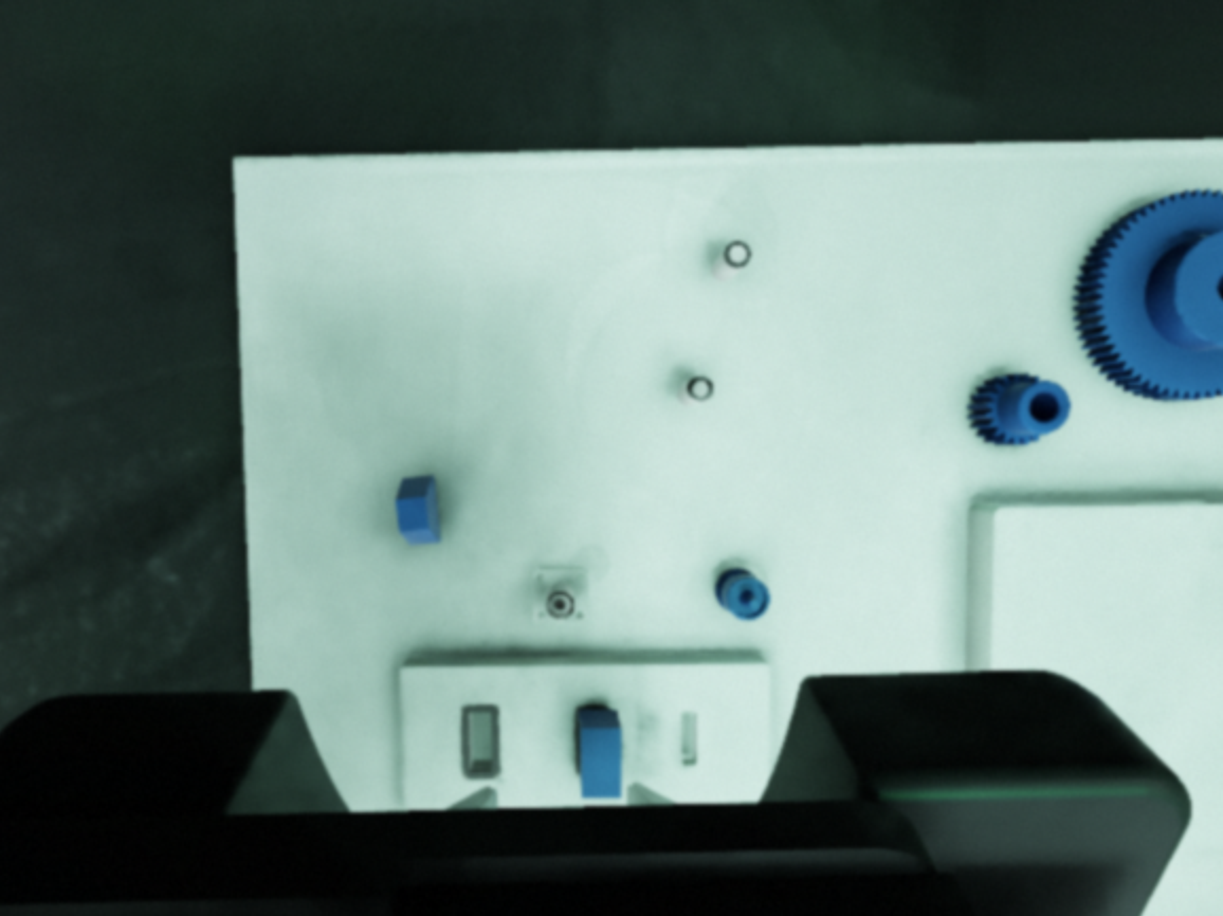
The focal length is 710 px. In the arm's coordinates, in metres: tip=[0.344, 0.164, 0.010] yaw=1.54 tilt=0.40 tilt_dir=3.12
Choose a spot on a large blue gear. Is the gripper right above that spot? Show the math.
Large blue gear: at (1211, 328)
Spot straight below the gripper: (560, 690)
Gap right in the picture ≈ 0.188 m
Gap up in the picture ≈ 0.105 m
Picture right, in the arm's axes = (cos(yaw), sin(yaw)) = (cos(1.54), sin(1.54)) = (0.031, 1.000)
Picture up, in the arm's axes = (-sin(yaw), cos(yaw)) = (-1.000, 0.031)
Move = gap right * picture right + gap up * picture up = 0.188 * (0.031, 1.000) + 0.105 * (-1.000, 0.031) = (-0.099, 0.191) m
New position = tip + move = (0.344, 0.164) + (-0.099, 0.191) = (0.245, 0.355) m
Length of the move = sqrt((-0.099)^2 + 0.191^2) = 0.215 m
Lined up (within 0.02 m)? 0.215 >= 0.02, so no
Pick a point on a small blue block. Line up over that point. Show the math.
Small blue block: at (415, 500)
Spot straight below the gripper: (560, 690)
Gap right in the picture ≈ -0.040 m
Gap up in the picture ≈ 0.062 m
Picture right, in the arm's axes = (cos(yaw), sin(yaw)) = (cos(1.54), sin(1.54)) = (0.031, 1.000)
Picture up, in the arm's axes = (-sin(yaw), cos(yaw)) = (-1.000, 0.031)
Move = gap right * picture right + gap up * picture up = -0.040 * (0.031, 1.000) + 0.062 * (-1.000, 0.031) = (-0.063, -0.038) m
New position = tip + move = (0.344, 0.164) + (-0.063, -0.038) = (0.281, 0.126) m
Length of the move = sqrt((-0.063)^2 + (-0.038)^2) = 0.074 m
Lined up to begin with (within 0.02 m)? 0.074 >= 0.02, so no
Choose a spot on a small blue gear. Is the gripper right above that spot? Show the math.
Small blue gear: at (1035, 411)
Spot straight below the gripper: (560, 690)
Gap right in the picture ≈ 0.145 m
Gap up in the picture ≈ 0.084 m
Picture right, in the arm's axes = (cos(yaw), sin(yaw)) = (cos(1.54), sin(1.54)) = (0.031, 1.000)
Picture up, in the arm's axes = (-sin(yaw), cos(yaw)) = (-1.000, 0.031)
Move = gap right * picture right + gap up * picture up = 0.145 * (0.031, 1.000) + 0.084 * (-1.000, 0.031) = (-0.080, 0.148) m
New position = tip + move = (0.344, 0.164) + (-0.080, 0.148) = (0.264, 0.312) m
Length of the move = sqrt((-0.080)^2 + 0.148^2) = 0.168 m
Lined up (within 0.02 m)? 0.168 >= 0.02, so no
